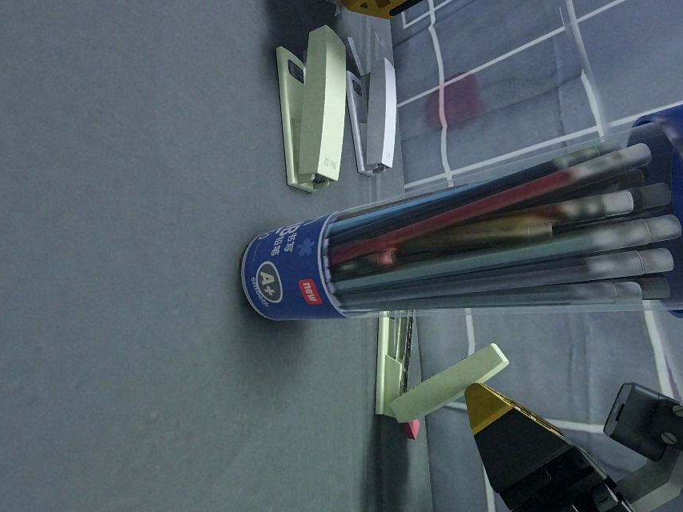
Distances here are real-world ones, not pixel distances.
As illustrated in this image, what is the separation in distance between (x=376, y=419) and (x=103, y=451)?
236mm

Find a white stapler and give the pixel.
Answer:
(381, 80)

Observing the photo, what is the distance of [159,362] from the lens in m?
0.140

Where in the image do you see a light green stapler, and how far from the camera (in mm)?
(479,366), 260 mm

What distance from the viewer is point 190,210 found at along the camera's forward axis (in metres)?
0.164

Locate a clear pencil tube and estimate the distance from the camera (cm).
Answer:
[444,236], 11.4 cm

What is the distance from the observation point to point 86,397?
11.6 cm

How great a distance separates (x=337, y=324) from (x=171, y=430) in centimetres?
14.8

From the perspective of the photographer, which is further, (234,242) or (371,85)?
(371,85)

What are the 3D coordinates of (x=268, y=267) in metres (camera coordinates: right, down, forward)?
(-0.042, 0.007, 0.168)

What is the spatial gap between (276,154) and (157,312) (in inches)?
5.66

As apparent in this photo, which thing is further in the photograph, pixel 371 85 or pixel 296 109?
pixel 371 85

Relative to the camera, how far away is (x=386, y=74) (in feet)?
1.046

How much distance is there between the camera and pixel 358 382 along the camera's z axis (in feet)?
0.912

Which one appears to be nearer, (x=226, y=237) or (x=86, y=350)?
(x=86, y=350)

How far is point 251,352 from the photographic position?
0.184 meters

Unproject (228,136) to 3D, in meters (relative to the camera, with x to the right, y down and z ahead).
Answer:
(-0.075, -0.079, 0.194)

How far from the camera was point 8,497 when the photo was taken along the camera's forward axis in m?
0.095

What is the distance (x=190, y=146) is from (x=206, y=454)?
169mm

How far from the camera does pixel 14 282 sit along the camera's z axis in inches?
4.07
